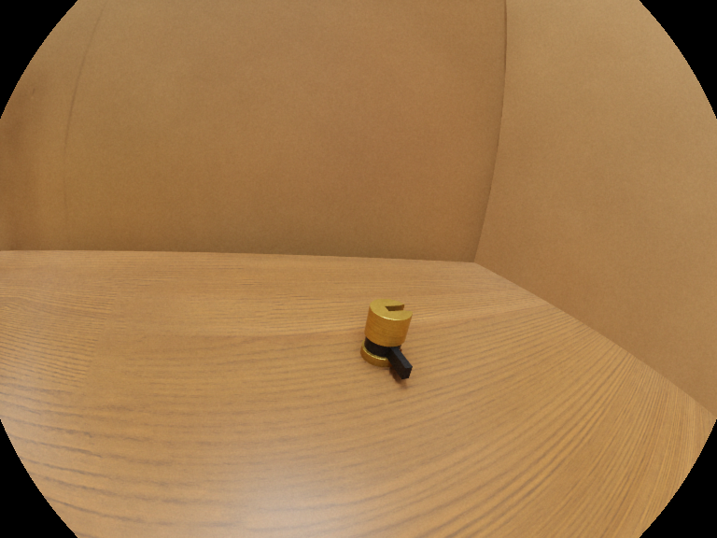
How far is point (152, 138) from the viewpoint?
0.235 meters

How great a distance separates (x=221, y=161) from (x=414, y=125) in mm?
272

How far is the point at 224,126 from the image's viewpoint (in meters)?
0.267

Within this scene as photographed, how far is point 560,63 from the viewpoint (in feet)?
0.826

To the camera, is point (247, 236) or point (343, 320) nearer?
point (343, 320)

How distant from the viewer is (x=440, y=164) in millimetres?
390

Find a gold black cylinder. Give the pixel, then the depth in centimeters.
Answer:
(393, 317), 15.6 centimeters

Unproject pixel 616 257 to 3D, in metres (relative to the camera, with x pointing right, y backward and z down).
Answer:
(0.334, -0.231, -0.015)

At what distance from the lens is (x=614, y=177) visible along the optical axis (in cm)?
22.3

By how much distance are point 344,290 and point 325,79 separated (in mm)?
271

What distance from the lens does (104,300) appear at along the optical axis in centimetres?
15.9

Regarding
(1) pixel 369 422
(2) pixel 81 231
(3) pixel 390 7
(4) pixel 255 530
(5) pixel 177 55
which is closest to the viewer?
(4) pixel 255 530

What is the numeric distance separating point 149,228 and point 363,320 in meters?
0.297

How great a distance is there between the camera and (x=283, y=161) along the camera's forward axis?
31.1cm

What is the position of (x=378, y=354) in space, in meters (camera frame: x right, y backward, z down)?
(0.013, -0.165, 0.054)

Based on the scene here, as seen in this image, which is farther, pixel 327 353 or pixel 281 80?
pixel 281 80

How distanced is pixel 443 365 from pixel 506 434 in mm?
70

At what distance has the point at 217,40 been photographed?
216mm
